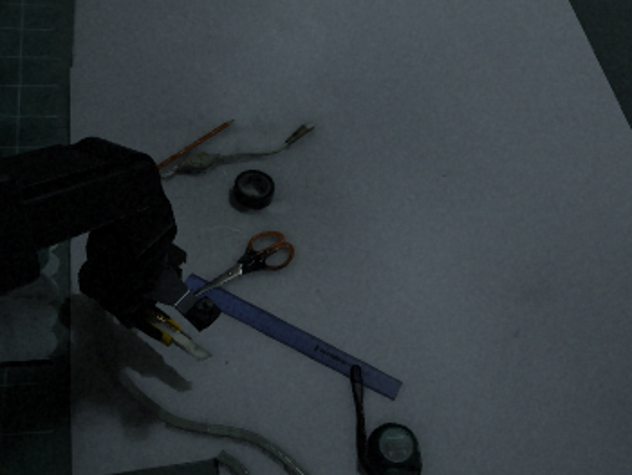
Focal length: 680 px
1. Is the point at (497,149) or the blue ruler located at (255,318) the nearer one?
The blue ruler located at (255,318).
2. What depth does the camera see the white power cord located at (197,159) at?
Around 99.7 cm.
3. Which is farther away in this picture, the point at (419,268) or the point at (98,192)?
The point at (419,268).
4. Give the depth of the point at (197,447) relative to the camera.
Around 77.9 cm.
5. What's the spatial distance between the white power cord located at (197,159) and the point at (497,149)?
Around 49.9 cm.
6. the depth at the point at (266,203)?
Around 98.2 cm.
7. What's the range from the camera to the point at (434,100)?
Around 118.2 cm.
